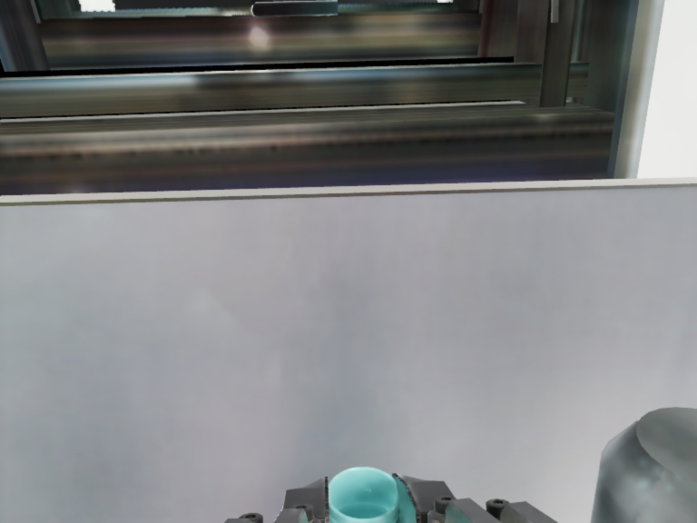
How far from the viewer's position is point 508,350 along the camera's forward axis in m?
0.25

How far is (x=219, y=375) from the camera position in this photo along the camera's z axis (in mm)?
250

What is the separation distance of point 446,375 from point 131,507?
0.15 metres

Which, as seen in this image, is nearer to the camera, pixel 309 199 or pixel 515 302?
pixel 309 199

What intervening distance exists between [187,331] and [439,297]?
103 millimetres

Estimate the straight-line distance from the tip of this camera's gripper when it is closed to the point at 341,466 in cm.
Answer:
5.1

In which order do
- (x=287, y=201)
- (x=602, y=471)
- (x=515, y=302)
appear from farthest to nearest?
1. (x=515, y=302)
2. (x=287, y=201)
3. (x=602, y=471)

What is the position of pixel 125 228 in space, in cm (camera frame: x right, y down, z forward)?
(-8.3, -1.2, 22.5)

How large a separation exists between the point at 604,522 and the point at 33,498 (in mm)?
236

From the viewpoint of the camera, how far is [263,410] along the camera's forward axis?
0.26m

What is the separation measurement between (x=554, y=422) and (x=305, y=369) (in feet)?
0.38

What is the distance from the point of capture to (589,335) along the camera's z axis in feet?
0.83

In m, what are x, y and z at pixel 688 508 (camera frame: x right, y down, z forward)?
(0.087, 0.063, 0.154)

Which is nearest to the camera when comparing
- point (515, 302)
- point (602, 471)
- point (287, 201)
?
point (602, 471)

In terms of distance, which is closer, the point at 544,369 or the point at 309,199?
the point at 309,199

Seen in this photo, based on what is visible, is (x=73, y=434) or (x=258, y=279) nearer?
(x=258, y=279)

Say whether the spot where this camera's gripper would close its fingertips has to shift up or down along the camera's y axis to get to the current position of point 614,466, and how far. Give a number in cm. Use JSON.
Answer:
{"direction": "up", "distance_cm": 2.3}

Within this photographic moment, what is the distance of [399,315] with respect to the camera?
0.24 metres

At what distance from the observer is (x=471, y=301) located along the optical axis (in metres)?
0.24

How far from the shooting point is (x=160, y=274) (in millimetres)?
232

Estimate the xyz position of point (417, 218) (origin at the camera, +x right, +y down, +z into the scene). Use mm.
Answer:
(27, -16, 229)

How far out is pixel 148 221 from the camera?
22.4 centimetres

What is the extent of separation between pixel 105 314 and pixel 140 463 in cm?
7.3

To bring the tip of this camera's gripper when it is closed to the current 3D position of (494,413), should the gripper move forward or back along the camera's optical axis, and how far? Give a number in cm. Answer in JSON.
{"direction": "forward", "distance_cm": 4.4}

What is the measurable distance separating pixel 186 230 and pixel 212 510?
0.445ft

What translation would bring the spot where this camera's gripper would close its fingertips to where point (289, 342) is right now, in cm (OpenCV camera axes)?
(-2.8, -4.9, 2.5)

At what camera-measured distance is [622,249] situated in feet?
0.78
